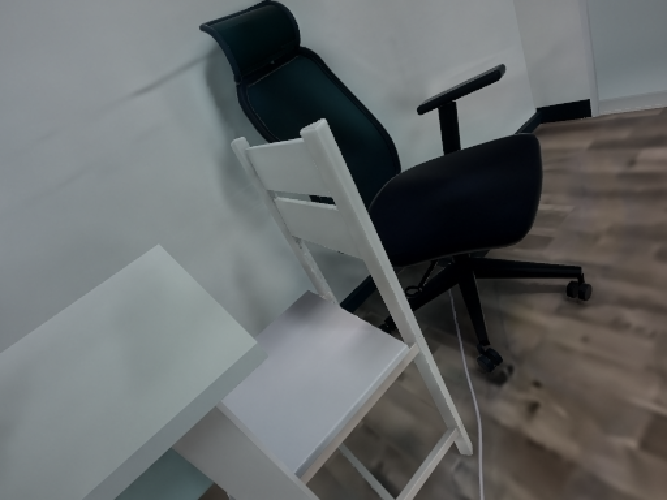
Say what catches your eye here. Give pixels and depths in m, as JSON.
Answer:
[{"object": "office chair", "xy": [272, 64], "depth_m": 1.148}, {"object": "white chair", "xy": [304, 380], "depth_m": 0.713}]

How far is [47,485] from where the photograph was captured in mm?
324

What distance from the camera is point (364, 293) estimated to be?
155.9 centimetres

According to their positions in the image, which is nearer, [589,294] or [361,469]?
[361,469]

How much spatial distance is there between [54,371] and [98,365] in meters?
0.111

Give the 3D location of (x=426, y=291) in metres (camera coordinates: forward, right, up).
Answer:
(1.265, 0.323, -0.142)

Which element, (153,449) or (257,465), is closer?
(153,449)

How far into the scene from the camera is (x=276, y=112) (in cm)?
112.5

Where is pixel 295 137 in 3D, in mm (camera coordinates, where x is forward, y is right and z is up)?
(1118, -118, 345)

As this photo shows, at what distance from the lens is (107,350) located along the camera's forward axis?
0.497m

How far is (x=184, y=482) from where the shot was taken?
39.1 centimetres

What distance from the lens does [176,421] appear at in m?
0.322

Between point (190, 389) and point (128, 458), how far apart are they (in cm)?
6.8

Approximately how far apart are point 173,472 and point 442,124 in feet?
3.981

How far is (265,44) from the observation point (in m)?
1.078

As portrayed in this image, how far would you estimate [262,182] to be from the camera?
83.2cm

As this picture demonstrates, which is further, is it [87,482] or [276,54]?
[276,54]

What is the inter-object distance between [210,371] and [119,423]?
101mm
